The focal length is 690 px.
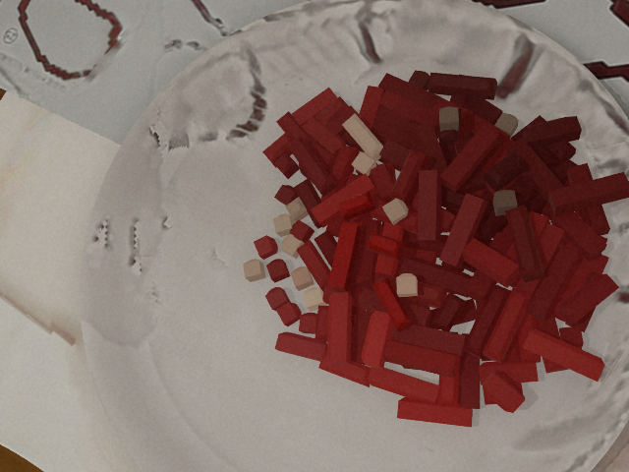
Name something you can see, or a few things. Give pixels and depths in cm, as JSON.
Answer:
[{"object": "small white block", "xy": [450, 121], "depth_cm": 21.2}, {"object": "small red block", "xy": [416, 333], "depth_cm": 20.2}]

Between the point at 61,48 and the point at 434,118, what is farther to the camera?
the point at 61,48

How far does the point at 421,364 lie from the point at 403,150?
67 millimetres

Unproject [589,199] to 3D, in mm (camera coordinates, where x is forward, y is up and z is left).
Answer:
(194, 10, -77)

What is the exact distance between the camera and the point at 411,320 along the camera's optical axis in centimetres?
19.9

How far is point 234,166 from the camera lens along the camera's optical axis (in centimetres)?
24.4

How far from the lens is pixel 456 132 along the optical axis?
21.6 centimetres

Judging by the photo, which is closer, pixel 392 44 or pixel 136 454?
pixel 136 454

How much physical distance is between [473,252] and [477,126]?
0.147 feet

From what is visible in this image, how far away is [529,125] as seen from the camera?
216 millimetres

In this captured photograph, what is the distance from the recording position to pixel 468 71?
0.760 feet

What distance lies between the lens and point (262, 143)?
244 mm

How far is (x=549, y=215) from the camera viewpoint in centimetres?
20.7

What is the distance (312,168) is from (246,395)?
0.247ft

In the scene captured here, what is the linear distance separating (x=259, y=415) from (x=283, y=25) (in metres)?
0.132

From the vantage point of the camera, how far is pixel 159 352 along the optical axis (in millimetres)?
231

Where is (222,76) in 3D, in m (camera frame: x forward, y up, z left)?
(0.247, 0.057, 0.033)
